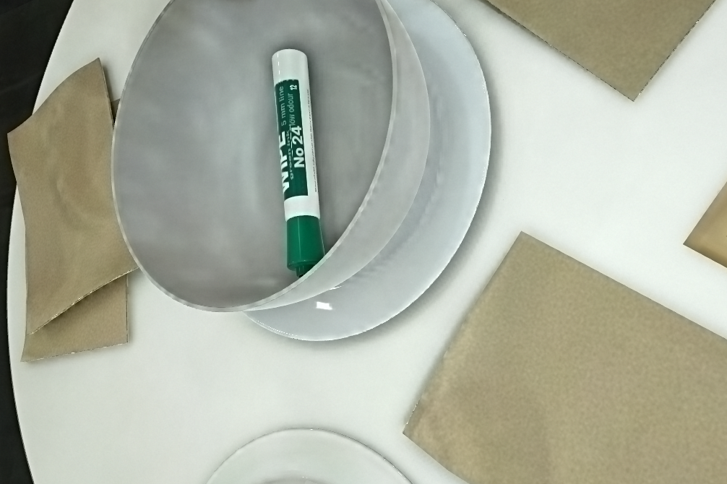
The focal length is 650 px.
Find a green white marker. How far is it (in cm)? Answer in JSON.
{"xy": [296, 71], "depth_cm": 33.6}
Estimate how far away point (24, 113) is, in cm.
180.5
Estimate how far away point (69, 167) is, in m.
0.45
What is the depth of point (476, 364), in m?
0.29
